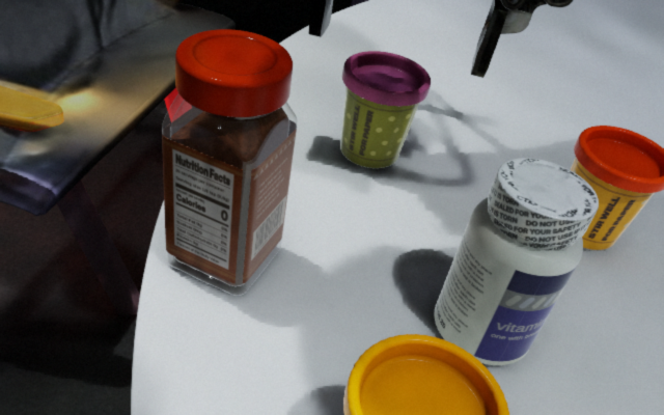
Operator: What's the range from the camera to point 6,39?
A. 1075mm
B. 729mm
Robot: A.
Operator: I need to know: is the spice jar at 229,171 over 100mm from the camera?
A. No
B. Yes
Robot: B.
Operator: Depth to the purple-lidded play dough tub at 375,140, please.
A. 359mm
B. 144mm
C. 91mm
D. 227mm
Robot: A.
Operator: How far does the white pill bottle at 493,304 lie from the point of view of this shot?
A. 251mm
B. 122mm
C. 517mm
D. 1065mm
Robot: A.
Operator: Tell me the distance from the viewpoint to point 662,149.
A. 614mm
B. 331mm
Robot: B.
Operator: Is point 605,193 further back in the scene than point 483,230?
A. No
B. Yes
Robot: B.
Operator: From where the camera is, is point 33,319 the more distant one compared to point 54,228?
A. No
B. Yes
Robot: A.
